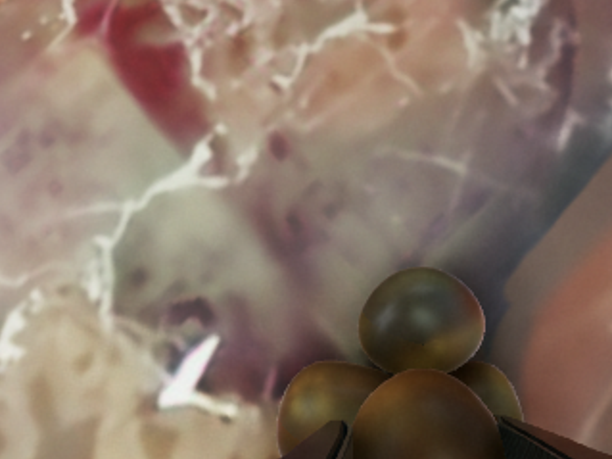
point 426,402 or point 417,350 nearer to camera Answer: point 426,402
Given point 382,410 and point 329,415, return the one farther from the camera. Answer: point 329,415
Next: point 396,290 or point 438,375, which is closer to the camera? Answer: point 438,375
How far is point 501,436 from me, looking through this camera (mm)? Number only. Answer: 85
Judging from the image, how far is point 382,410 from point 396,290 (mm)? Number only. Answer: 32
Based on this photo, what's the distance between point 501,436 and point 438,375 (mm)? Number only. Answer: 17
